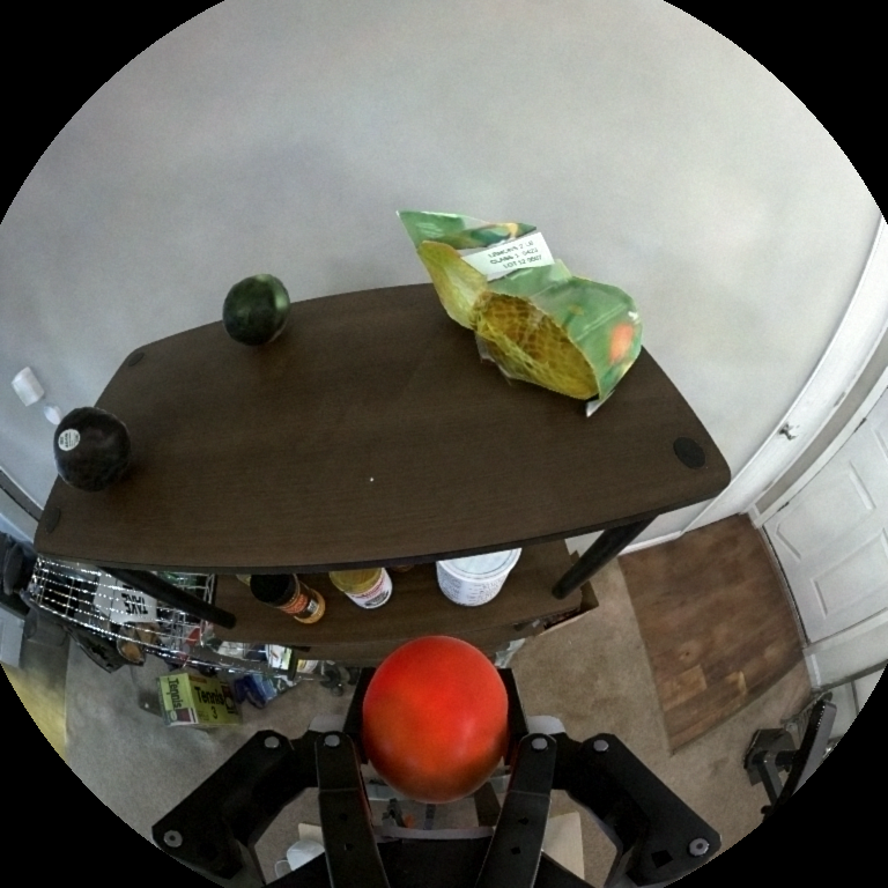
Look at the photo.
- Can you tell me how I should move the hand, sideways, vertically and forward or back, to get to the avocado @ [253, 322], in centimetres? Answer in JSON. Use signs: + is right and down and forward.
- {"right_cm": -15.5, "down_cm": -19.1, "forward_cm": 13.6}
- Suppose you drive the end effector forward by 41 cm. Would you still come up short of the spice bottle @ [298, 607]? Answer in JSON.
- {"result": false}
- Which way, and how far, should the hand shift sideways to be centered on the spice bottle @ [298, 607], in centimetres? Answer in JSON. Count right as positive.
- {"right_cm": -18.8}
